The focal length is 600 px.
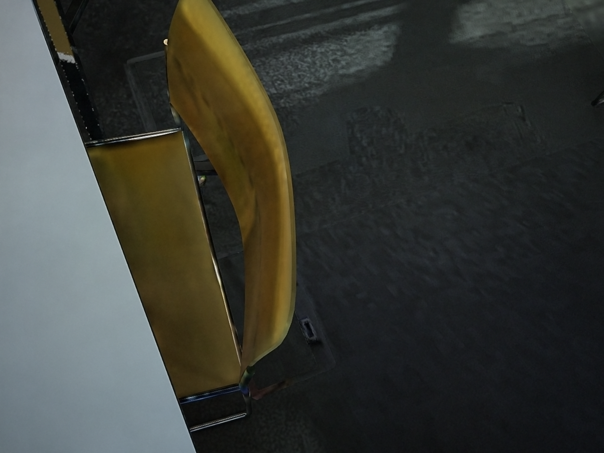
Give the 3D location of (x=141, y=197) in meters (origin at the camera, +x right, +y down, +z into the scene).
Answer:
(-0.269, -0.050, 1.000)

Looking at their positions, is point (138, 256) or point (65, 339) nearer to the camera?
point (65, 339)

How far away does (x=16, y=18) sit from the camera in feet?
2.33

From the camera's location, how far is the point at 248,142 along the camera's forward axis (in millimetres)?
779

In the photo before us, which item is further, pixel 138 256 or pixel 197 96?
pixel 138 256

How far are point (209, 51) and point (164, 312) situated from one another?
409 mm

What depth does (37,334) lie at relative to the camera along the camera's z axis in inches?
22.85

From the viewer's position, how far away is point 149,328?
0.60 metres

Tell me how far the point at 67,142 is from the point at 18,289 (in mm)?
170

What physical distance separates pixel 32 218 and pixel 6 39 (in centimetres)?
23.3

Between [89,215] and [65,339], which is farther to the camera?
[89,215]

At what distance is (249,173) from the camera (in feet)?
2.67

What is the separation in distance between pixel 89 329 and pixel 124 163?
477 millimetres

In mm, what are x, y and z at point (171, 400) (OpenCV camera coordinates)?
(-126, 167, 573)

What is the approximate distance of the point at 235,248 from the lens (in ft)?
4.63

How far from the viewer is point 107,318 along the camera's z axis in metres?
0.59

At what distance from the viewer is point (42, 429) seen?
550 mm
